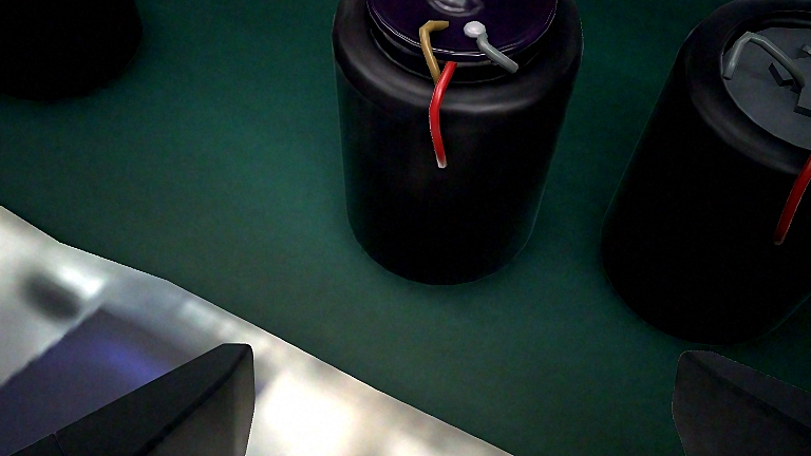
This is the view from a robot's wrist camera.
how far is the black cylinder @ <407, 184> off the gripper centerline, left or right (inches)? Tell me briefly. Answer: Something like 0.3 inches left.
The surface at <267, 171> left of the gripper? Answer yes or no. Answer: yes
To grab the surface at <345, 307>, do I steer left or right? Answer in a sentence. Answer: It's left for the surface at <345, 307>.
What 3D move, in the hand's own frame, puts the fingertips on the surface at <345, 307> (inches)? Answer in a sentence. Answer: You'd move 1.0 inches left, 1.6 inches down and 4.7 inches forward.
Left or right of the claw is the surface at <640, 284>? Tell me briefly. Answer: right
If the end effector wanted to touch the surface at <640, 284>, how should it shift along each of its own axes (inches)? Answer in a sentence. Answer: In the end effector's own frame, reaching the surface at <640, 284> takes a move of 2.4 inches right, 1.1 inches down and 4.3 inches forward.
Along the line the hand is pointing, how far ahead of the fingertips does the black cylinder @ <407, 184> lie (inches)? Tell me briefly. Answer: 3.6 inches in the pointing direction.
